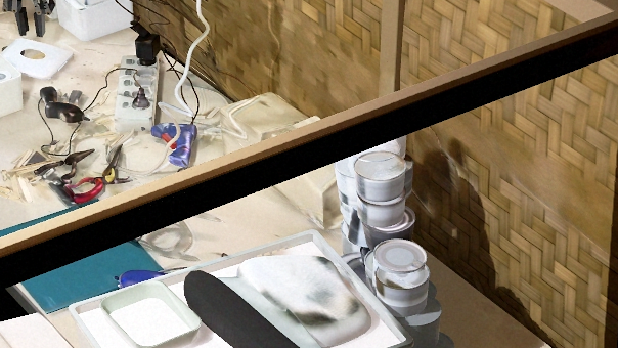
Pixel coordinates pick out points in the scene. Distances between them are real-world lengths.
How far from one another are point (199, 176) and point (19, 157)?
52.19 inches

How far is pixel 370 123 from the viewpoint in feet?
7.750

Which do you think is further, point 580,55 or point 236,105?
point 236,105

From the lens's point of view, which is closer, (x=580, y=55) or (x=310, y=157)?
(x=310, y=157)

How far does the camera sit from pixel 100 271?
3200mm

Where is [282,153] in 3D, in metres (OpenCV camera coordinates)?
(-0.032, -0.026, 2.301)

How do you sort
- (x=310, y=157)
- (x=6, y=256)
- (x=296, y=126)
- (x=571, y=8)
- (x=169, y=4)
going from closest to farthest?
(x=6, y=256) < (x=310, y=157) < (x=571, y=8) < (x=296, y=126) < (x=169, y=4)

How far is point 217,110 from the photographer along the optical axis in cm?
364.4

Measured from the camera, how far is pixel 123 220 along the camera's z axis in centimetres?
220.5

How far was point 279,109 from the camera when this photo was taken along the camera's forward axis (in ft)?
11.342

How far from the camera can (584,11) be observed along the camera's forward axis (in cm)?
263.5

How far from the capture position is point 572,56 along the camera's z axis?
2519mm

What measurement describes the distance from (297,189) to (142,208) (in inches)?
44.22

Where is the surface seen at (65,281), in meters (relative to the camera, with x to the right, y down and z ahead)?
(-0.410, 0.182, 3.178)

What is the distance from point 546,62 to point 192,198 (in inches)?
21.45

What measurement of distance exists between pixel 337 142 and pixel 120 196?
0.291m

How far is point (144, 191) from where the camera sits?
87.95 inches
